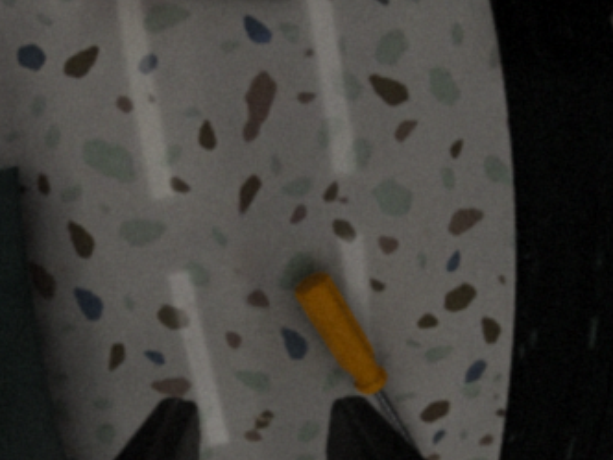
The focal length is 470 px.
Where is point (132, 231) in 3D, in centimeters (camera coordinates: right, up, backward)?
(-7.9, -0.1, -20.1)

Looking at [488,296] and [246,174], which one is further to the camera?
[488,296]

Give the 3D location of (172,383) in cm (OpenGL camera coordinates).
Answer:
(-6.7, -7.8, -22.2)

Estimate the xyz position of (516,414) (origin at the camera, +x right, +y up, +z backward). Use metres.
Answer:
(0.135, -0.115, -0.260)

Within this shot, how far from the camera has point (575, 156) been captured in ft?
0.740

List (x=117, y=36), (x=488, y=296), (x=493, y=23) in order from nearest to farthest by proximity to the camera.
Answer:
(x=117, y=36) < (x=493, y=23) < (x=488, y=296)

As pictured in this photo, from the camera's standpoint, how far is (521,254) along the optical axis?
0.233 metres

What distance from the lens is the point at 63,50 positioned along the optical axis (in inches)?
7.00

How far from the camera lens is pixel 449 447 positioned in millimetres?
260

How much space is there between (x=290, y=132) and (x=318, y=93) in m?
0.021

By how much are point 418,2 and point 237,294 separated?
6.38 inches

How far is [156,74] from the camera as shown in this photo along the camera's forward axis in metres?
0.188

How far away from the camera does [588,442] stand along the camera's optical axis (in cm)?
28.2

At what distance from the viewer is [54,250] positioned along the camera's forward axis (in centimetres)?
19.7

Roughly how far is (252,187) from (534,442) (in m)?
0.251

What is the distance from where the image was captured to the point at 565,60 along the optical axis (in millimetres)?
213

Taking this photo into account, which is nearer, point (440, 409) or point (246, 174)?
point (246, 174)

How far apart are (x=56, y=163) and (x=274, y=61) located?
0.357ft

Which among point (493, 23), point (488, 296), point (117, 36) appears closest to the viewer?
point (117, 36)

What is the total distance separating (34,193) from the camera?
0.622 feet

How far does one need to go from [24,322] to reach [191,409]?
0.519 feet

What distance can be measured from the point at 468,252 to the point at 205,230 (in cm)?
13.1

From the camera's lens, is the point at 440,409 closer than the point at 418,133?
No
